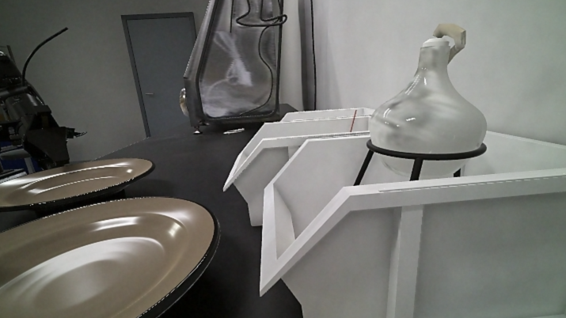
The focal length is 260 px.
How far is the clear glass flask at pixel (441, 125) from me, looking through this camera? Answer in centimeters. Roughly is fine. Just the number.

17

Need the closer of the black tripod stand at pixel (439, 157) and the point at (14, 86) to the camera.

black tripod stand at pixel (439, 157)

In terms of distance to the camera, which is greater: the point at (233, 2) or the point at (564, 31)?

point at (233, 2)

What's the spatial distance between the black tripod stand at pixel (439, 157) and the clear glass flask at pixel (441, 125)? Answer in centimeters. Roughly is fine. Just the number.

2

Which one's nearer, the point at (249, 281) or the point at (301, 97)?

point at (249, 281)

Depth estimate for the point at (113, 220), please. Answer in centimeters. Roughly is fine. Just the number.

29

